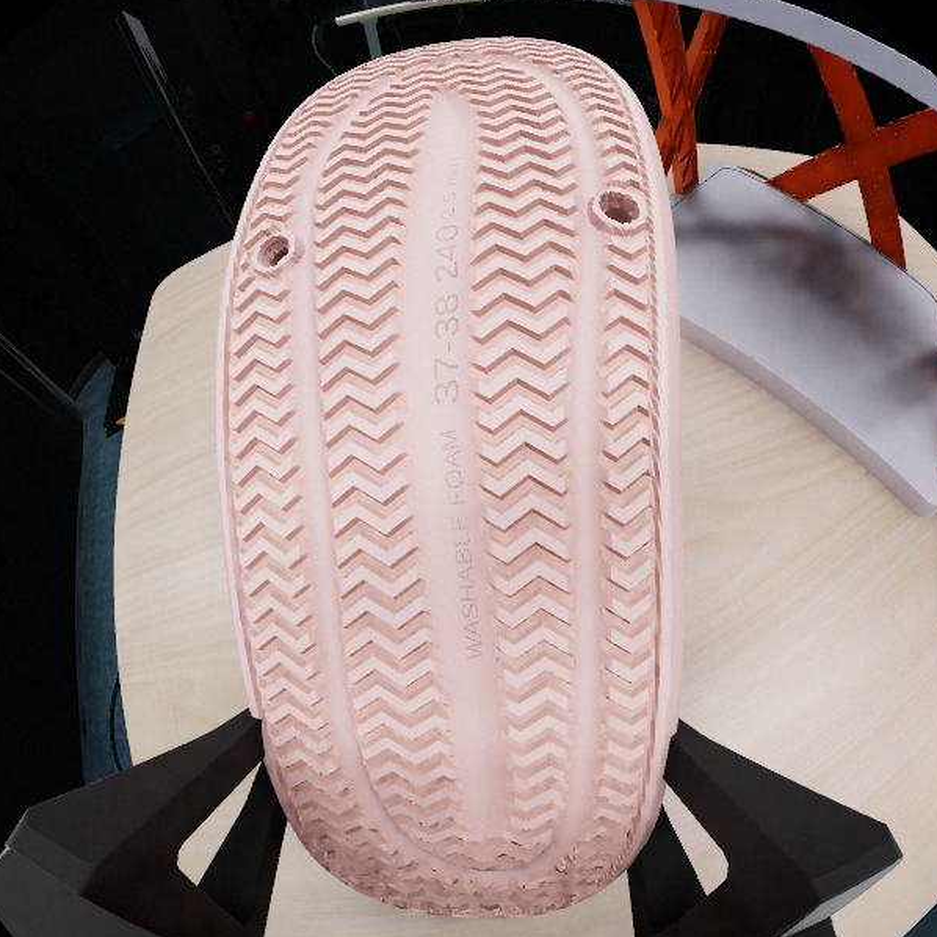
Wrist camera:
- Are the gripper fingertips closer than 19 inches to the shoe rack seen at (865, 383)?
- yes
